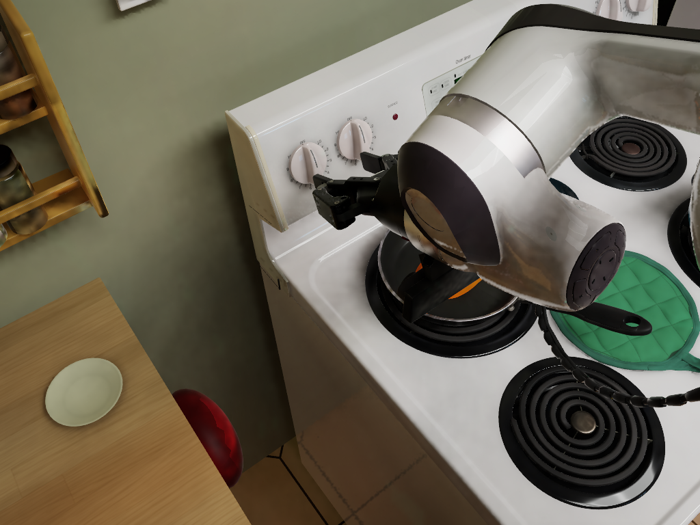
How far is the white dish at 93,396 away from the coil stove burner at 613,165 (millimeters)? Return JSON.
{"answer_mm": 847}
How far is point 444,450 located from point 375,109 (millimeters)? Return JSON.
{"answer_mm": 433}
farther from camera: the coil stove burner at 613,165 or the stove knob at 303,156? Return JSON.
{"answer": "coil stove burner"}
